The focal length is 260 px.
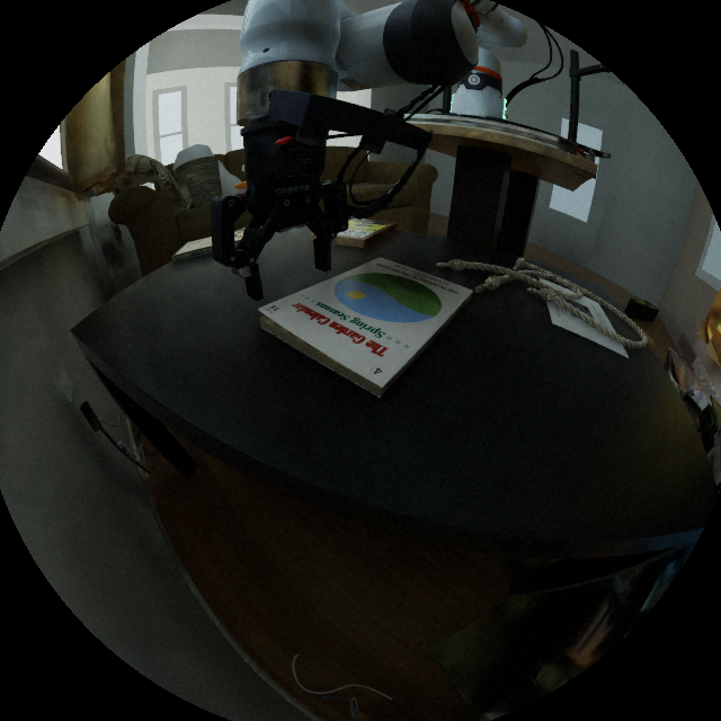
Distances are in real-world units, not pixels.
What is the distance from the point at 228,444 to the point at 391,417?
101 mm

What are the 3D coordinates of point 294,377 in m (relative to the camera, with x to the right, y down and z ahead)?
(-0.047, 0.012, 0.183)

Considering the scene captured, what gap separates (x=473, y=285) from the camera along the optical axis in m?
0.317

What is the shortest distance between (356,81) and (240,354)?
0.294 metres

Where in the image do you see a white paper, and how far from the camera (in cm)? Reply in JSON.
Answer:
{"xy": [588, 330], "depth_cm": 24.9}

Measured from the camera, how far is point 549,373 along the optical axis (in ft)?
0.628

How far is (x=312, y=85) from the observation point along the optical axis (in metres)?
0.118

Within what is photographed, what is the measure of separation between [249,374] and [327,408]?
0.068 metres

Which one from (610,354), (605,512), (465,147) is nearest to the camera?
(605,512)

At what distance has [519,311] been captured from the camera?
273mm

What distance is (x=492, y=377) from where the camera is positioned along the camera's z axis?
18.7 centimetres

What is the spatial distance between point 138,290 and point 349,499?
0.460 metres

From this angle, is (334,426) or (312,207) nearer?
(334,426)

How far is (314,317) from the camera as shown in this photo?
0.217 metres

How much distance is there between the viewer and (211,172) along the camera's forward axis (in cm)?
91.7

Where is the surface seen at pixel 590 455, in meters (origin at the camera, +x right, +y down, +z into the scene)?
(0.163, 0.067, 0.127)

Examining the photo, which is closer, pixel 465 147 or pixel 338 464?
pixel 338 464

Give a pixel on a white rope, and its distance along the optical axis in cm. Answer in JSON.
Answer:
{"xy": [549, 294], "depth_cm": 28.8}

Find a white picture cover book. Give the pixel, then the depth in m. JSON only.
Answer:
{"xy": [340, 311], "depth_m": 0.227}

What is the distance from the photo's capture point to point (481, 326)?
24.2 cm
